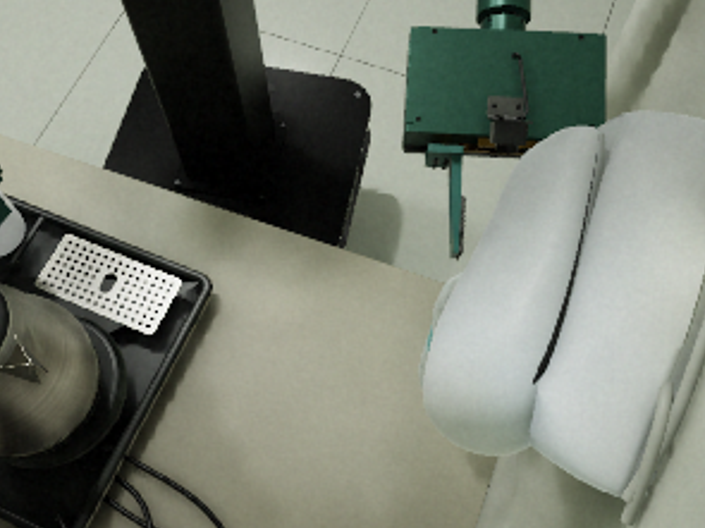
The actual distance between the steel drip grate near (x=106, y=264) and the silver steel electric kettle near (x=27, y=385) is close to 22.9 centimeters.
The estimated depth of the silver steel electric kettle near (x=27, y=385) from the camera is 66.1 centimeters.
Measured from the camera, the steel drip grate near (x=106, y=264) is 86.4 centimeters away.
